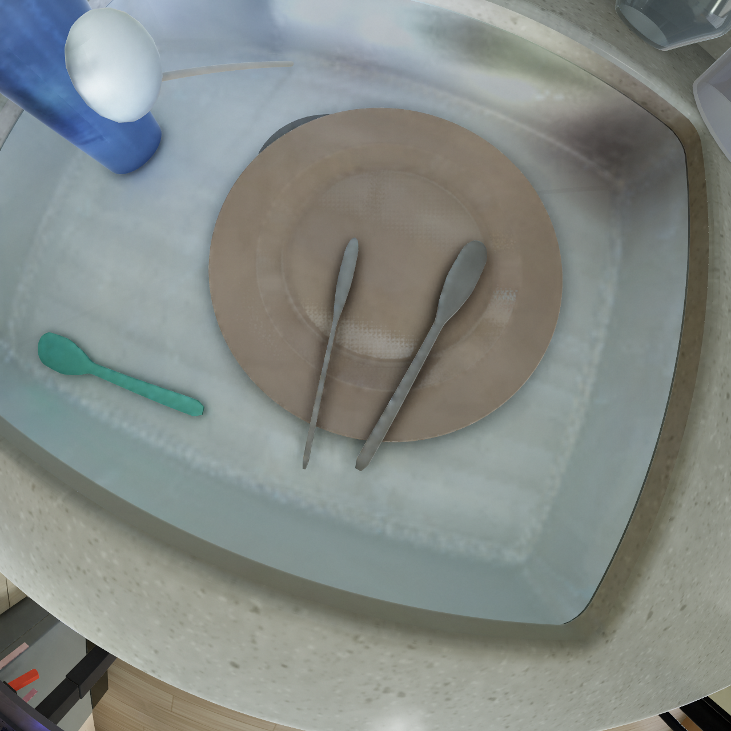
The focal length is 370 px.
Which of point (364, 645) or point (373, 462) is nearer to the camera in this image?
point (364, 645)

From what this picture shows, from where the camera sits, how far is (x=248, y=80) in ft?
0.870

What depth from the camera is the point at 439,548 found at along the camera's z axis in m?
0.257

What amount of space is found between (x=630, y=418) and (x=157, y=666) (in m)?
0.323

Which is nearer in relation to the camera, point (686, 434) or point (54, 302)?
point (686, 434)

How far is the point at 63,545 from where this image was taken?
127 millimetres

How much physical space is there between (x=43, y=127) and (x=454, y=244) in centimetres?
38.2

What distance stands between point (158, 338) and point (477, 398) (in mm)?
241

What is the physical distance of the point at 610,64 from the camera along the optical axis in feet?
0.518

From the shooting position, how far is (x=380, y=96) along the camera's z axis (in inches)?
10.61

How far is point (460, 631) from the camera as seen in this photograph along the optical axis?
144 millimetres

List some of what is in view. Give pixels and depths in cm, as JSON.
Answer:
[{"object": "long grey utensil", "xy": [456, 280], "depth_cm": 25.5}, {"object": "slender grey utensil", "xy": [341, 298], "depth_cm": 24.8}, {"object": "teal spoon", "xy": [54, 345], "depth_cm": 24.9}]

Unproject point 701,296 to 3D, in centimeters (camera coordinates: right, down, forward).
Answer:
(20.5, -4.2, 15.9)

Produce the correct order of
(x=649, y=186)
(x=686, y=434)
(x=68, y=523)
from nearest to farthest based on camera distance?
(x=68, y=523), (x=686, y=434), (x=649, y=186)

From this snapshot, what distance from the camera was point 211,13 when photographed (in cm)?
21.3

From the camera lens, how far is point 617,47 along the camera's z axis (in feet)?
0.485

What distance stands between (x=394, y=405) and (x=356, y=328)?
0.061 m

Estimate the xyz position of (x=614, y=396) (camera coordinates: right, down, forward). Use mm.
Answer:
(184, 23, 231)
